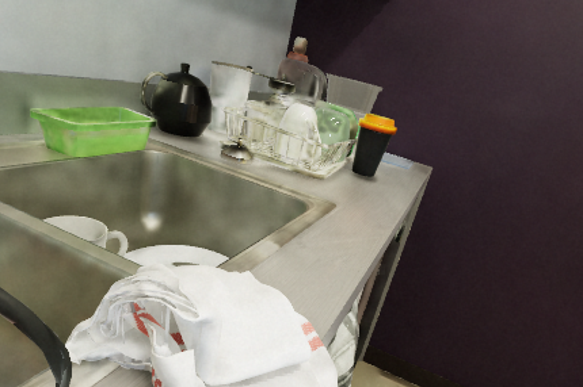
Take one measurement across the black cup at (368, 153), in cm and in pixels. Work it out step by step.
Actual size ≈ 15.5 cm
Edges: (361, 175), (381, 116)
Size in the image = √((381 - 361)² + (175 - 116)²) = 62 px
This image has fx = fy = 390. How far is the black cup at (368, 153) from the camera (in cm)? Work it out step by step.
Distance from the camera = focal length × actual size / size in the image = 390 × 15.5 / 62 = 97.5 cm
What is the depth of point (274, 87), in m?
1.270
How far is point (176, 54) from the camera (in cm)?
99.8
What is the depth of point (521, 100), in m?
1.291
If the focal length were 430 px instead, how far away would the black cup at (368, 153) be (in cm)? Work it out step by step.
Distance from the camera = focal length × actual size / size in the image = 430 × 15.5 / 62 = 107.5 cm
